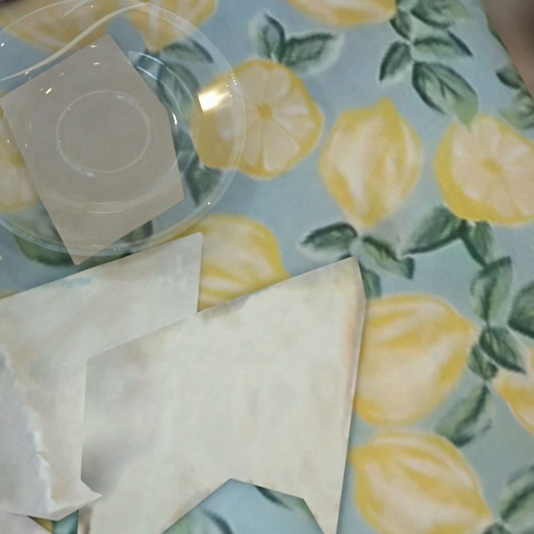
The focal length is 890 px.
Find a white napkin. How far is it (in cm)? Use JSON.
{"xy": [45, 354], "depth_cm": 50.8}
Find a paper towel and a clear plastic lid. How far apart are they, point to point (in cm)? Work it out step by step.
Paper towel: pixel (233, 370), depth ≈ 51.5 cm
Clear plastic lid: pixel (90, 154), depth ≈ 54.5 cm
Gap across the image ≈ 15.8 cm
Depth gap = 54.5 - 51.5 = 3.0 cm
Total distance = √(gap across the image² + depth gap²) = √(15.8² + 3.0²) = 16.1 cm
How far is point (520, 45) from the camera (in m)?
1.492
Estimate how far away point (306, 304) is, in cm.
53.0
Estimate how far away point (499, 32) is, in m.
1.495
